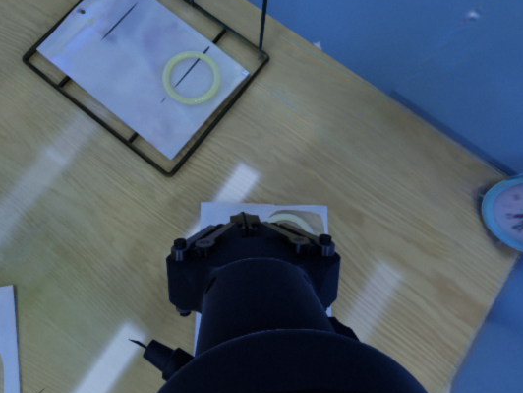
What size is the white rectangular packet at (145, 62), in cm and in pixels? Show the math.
True span ≈ 24.0 cm
Edges: (76, 5), (209, 116)
Span in the image = √((209 − 76)² + (116 − 5)²) = 173 px
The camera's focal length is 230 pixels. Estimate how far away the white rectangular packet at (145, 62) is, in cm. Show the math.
Depth = focal length × true span / span in the image = 230 × 24.0 / 173 = 31.9 cm
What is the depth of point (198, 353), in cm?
6.7
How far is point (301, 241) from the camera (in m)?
0.123
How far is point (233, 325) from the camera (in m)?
0.063
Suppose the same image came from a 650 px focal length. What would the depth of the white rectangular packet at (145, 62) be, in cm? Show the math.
Depth = focal length × true span / span in the image = 650 × 24.0 / 173 = 90.2 cm
